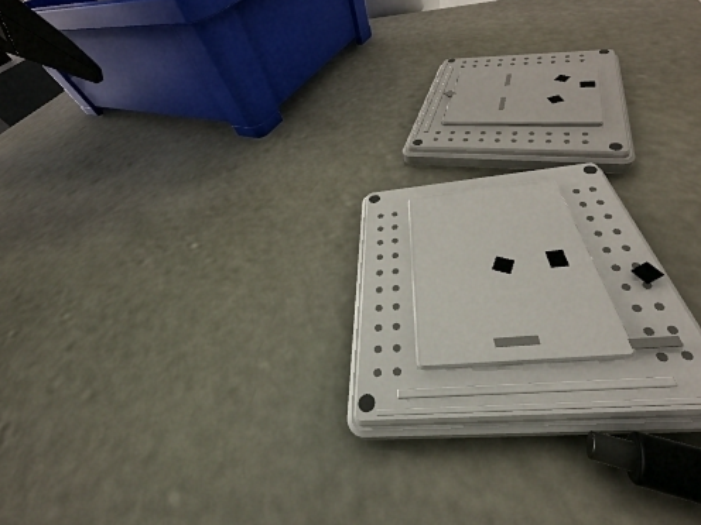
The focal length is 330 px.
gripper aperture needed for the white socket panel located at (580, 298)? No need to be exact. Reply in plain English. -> Close to 0.08 metres.
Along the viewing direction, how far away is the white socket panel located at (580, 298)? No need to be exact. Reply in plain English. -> Looks like 0.08 metres.
